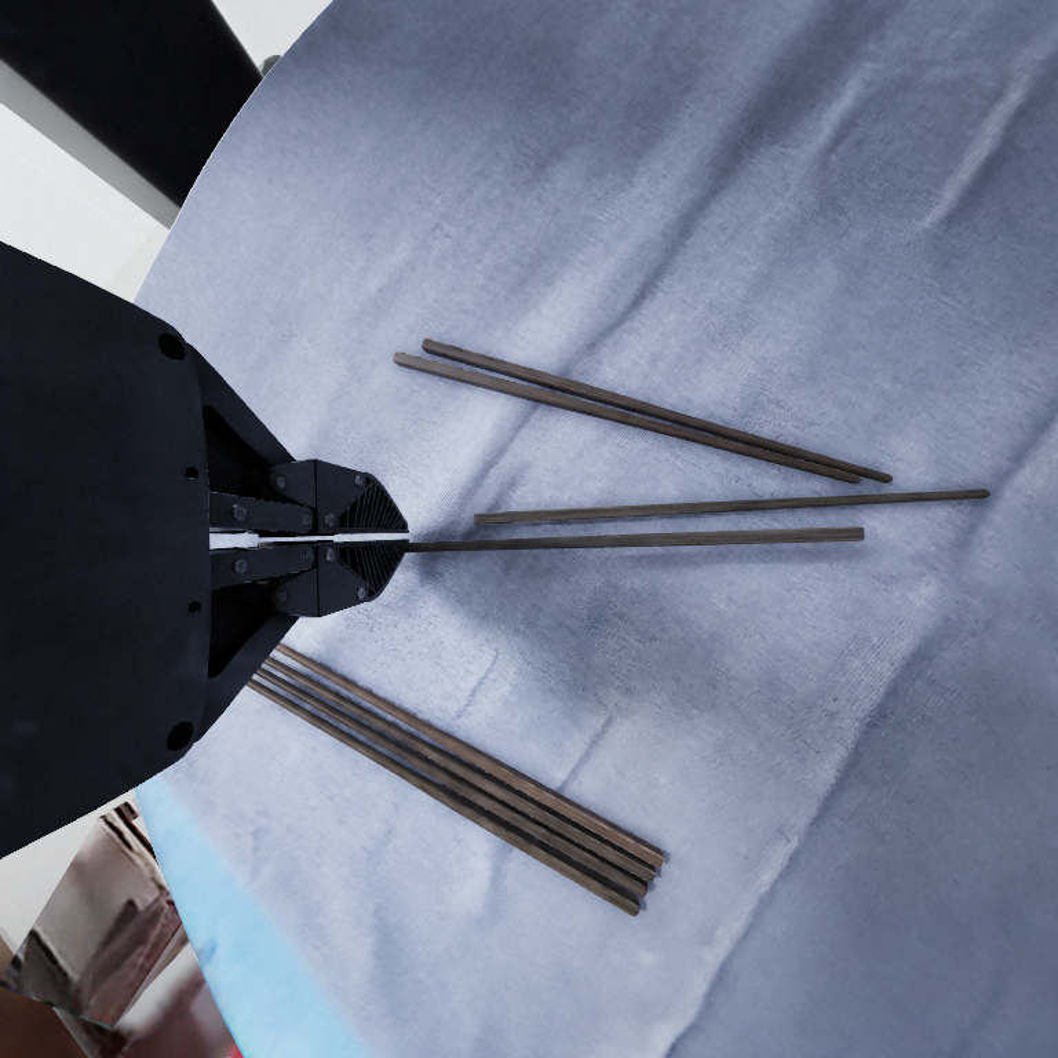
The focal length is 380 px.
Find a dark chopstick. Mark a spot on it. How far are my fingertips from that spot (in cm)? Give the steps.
Where the fingertips would meet: at (383, 548), depth ≈ 19.5 cm
Dark chopstick: at (768, 537), depth ≈ 16.6 cm
Ahead = object depth - fingertip depth = 16.6 - 19.5 = -2.9 cm
Right of the fingertips ≈ 17.6 cm
Down from the fingertips ≈ -0.6 cm
Distance = √(ahead² + right² + down²) = √((-2.9)² + 17.6² + (-0.6)²) = 17.8 cm
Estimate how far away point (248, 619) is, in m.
0.108
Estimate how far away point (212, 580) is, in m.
0.085
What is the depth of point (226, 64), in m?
0.328
